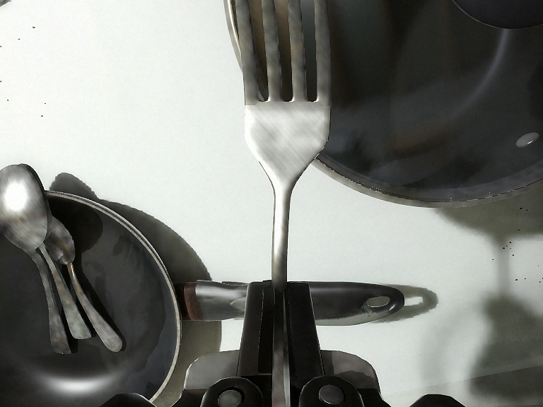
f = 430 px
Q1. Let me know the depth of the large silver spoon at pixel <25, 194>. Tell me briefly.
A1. The camera is 29.3 cm from the large silver spoon at pixel <25, 194>.

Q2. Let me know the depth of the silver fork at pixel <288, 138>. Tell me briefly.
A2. The camera is 11.9 cm from the silver fork at pixel <288, 138>.

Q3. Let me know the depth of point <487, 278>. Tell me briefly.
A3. The camera is 34.4 cm from point <487, 278>.

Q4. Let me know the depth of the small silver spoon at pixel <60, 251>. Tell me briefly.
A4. The camera is 34.5 cm from the small silver spoon at pixel <60, 251>.

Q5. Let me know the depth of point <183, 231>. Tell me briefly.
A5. The camera is 34.3 cm from point <183, 231>.

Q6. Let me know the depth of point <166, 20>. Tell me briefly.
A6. The camera is 30.3 cm from point <166, 20>.

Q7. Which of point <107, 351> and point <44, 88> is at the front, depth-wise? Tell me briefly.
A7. Point <44, 88> sits closer.

